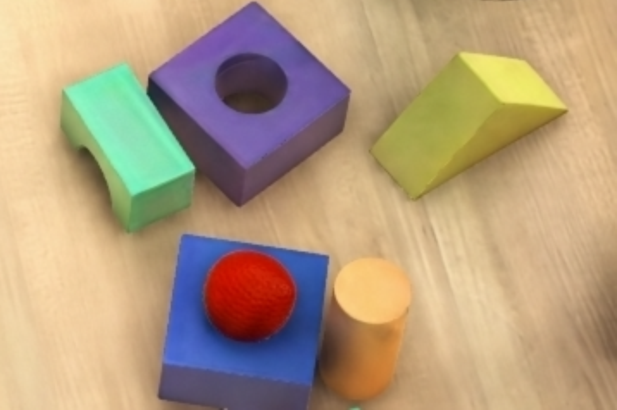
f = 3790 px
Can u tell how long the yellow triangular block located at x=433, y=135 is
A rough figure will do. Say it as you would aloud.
Ten centimetres
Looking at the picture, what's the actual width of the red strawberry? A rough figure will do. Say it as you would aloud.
Five centimetres
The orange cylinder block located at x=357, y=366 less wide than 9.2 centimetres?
Yes
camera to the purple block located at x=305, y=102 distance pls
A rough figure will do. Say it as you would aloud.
One hundred ninety-six centimetres
